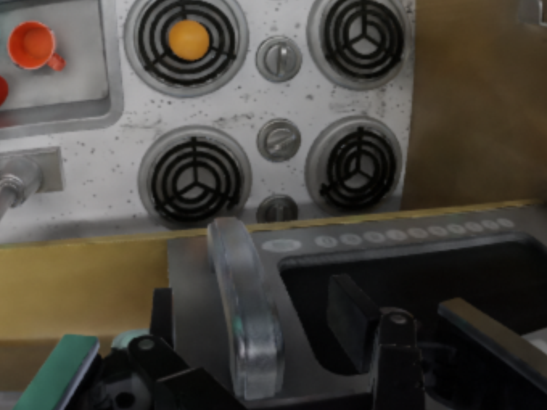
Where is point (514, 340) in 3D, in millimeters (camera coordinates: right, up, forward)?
(69, -36, 108)

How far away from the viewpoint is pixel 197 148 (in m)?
0.492

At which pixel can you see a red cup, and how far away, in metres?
(29, 53), 0.458 metres

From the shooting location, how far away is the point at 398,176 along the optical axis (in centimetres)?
56.5

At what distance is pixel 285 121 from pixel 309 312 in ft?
1.059

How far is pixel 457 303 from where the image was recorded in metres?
0.131

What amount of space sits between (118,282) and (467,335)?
0.718 feet

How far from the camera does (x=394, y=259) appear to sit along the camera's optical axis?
0.271 metres

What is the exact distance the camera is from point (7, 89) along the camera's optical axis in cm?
46.0

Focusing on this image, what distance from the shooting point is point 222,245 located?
19.9cm

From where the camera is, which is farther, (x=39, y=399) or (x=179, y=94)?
(x=179, y=94)

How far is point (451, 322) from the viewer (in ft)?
0.413

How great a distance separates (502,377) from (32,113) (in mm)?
531

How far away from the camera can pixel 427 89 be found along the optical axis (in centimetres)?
50.4

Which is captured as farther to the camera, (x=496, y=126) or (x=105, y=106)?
(x=105, y=106)

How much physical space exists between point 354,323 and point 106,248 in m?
0.173

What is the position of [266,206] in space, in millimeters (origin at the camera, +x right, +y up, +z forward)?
(-9, -2, 544)

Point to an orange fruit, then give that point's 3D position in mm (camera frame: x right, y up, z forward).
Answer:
(182, 34), at (-82, 165, 397)
